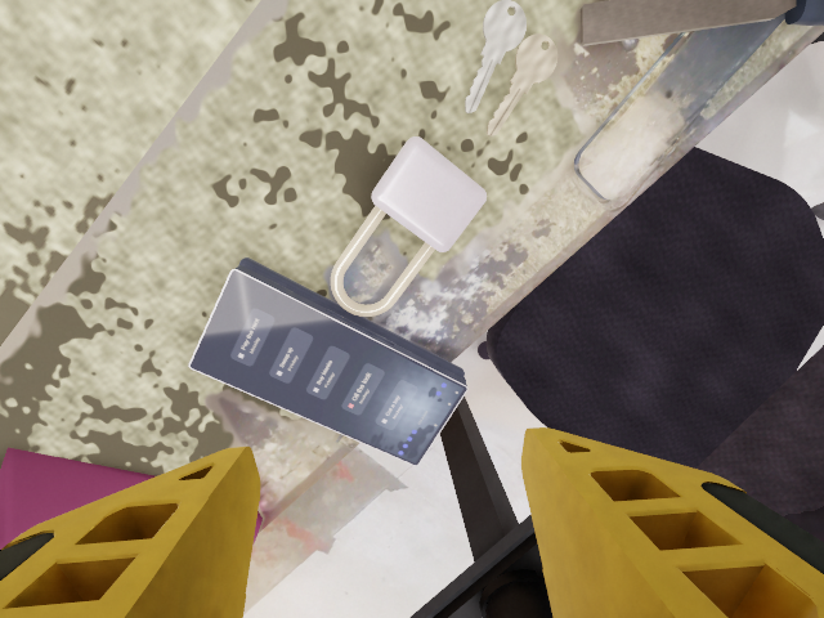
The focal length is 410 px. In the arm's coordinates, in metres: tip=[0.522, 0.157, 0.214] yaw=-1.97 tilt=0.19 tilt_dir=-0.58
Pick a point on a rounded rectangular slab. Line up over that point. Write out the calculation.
Rounded rectangular slab: at (706, 62)
Going straight down, the gripper lands at: (378, 268)
Error right in the image ≈ 0.201 m
Error up in the image ≈ 0.117 m
Image right, in the arm's axes = (cos(yaw), sin(yaw)) = (cos(-1.97), sin(-1.97)) = (-0.389, -0.921)
Image up, in the arm's axes = (-sin(yaw), cos(yaw)) = (0.921, -0.389)
Move = error right × image right + error up × image up = 0.201 × (-0.389, -0.921) + 0.117 × (0.921, -0.389) = (0.030, -0.231) m
New position = tip + move = (0.522, 0.157) + (0.030, -0.231) = (0.552, -0.074) m
Distance to move = √(0.030² + (-0.231)²) = 0.233 m
Lined up before moving (within 0.02 m)? 0.233 ≥ 0.02, so no
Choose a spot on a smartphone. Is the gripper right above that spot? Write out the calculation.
Smartphone: at (388, 415)
Going straight down, the gripper lands at: (378, 268)
Error right in the image ≈ 0.003 m
Error up in the image ≈ -0.099 m
Image right, in the arm's axes = (cos(yaw), sin(yaw)) = (cos(-1.97), sin(-1.97)) = (-0.389, -0.921)
Image up, in the arm's axes = (-sin(yaw), cos(yaw)) = (0.921, -0.389)
Move = error right × image right + error up × image up = 0.003 × (-0.389, -0.921) + (-0.099) × (0.921, -0.389) = (-0.092, 0.036) m
New position = tip + move = (0.522, 0.157) + (-0.092, 0.036) = (0.430, 0.193) m
Distance to move = √((-0.092)² + 0.036²) = 0.099 m
Lined up (within 0.02 m)? 0.099 ≥ 0.02, so no
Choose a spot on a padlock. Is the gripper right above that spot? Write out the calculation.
Padlock: at (437, 200)
Going straight down, the gripper lands at: (378, 268)
Error right in the image ≈ 0.037 m
Error up in the image ≈ 0.044 m
Image right, in the arm's axes = (cos(yaw), sin(yaw)) = (cos(-1.97), sin(-1.97)) = (-0.389, -0.921)
Image up, in the arm's axes = (-sin(yaw), cos(yaw)) = (0.921, -0.389)
Move = error right × image right + error up × image up = 0.037 × (-0.389, -0.921) + 0.044 × (0.921, -0.389) = (0.026, -0.051) m
New position = tip + move = (0.522, 0.157) + (0.026, -0.051) = (0.548, 0.106) m
Distance to move = √(0.026² + (-0.051)²) = 0.057 m
Lined up (within 0.02 m)? 0.057 ≥ 0.02, so no
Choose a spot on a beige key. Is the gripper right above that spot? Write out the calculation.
Beige key: at (528, 59)
Going straight down, the gripper lands at: (378, 268)
Error right in the image ≈ 0.094 m
Error up in the image ≈ 0.120 m
Image right, in the arm's axes = (cos(yaw), sin(yaw)) = (cos(-1.97), sin(-1.97)) = (-0.389, -0.921)
Image up, in the arm's axes = (-sin(yaw), cos(yaw)) = (0.921, -0.389)
Move = error right × image right + error up × image up = 0.094 × (-0.389, -0.921) + 0.120 × (0.921, -0.389) = (0.074, -0.133) m
New position = tip + move = (0.522, 0.157) + (0.074, -0.133) = (0.596, 0.024) m
Distance to move = √(0.074² + (-0.133)²) = 0.152 m
Lined up (within 0.02 m)? 0.152 ≥ 0.02, so no
